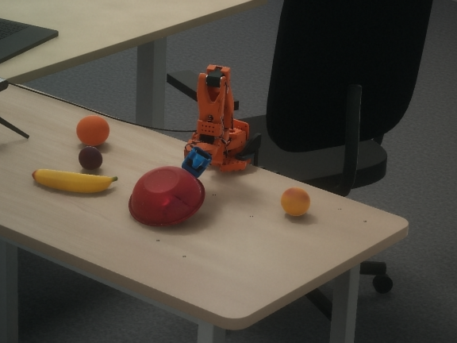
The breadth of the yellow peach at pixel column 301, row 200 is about 0.06 m.
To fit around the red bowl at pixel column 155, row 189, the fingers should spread 0.14 m.
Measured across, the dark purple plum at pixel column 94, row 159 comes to 0.05 m.
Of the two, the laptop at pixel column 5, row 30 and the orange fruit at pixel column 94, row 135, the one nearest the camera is the orange fruit.
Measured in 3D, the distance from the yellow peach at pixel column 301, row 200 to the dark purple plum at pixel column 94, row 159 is 0.50 m.
